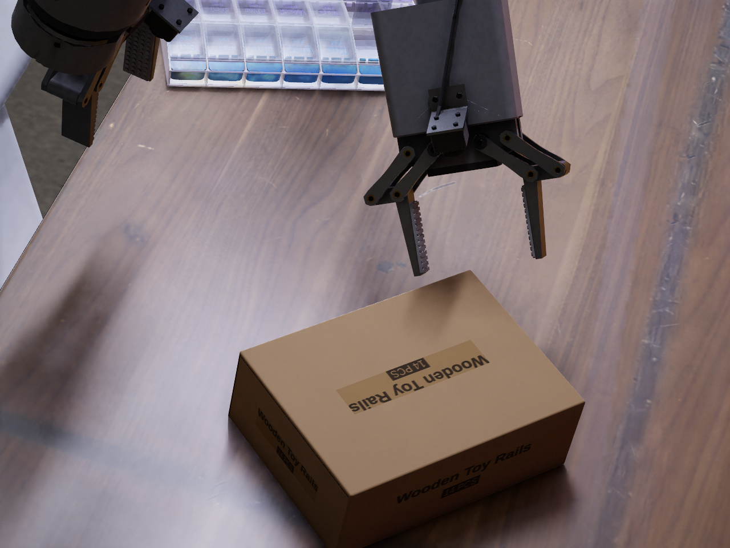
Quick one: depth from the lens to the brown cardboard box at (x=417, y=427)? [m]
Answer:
1.59 metres
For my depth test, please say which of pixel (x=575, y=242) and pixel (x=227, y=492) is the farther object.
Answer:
pixel (x=575, y=242)
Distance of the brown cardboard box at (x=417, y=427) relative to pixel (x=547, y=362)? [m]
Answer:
0.12 metres
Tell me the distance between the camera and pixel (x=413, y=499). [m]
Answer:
1.58 metres
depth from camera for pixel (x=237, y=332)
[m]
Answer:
1.72 metres
